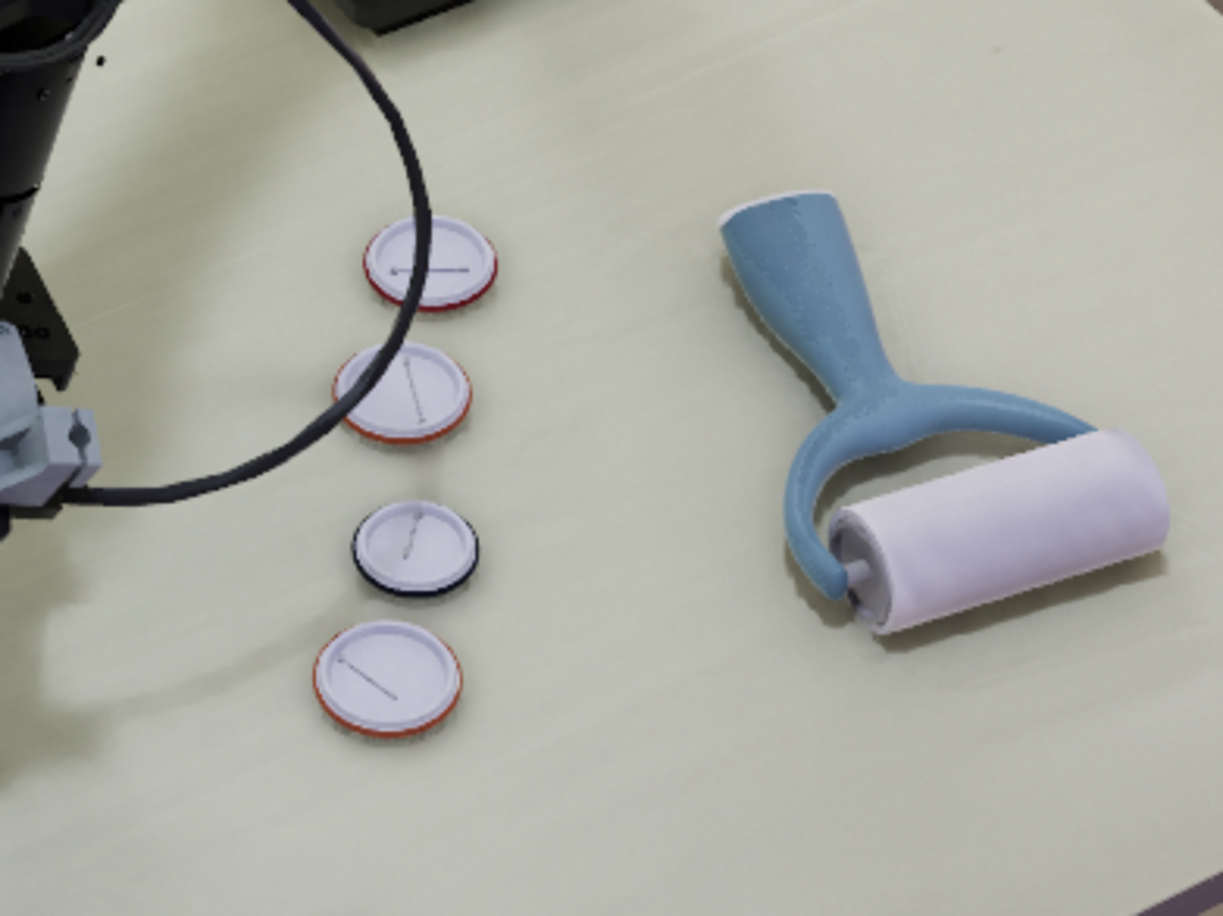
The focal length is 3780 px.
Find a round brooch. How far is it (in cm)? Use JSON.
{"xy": [405, 564], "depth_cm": 130.9}
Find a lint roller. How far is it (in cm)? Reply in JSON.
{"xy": [783, 236], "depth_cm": 137.2}
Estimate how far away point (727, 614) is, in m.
1.295
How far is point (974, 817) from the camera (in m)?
1.230
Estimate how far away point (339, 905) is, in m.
1.214
